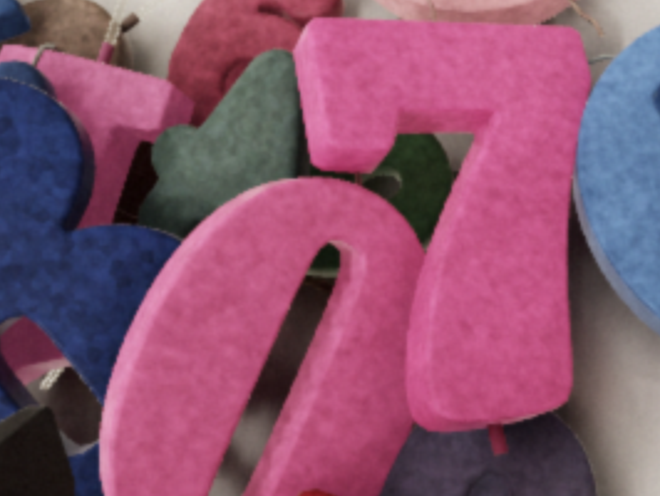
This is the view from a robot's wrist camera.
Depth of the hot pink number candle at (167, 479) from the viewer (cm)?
15.4 centimeters.

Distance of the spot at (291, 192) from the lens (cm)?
15.9 centimeters.

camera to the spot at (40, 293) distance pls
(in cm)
16.7 centimeters.

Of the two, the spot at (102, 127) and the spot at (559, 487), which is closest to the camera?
The spot at (559, 487).

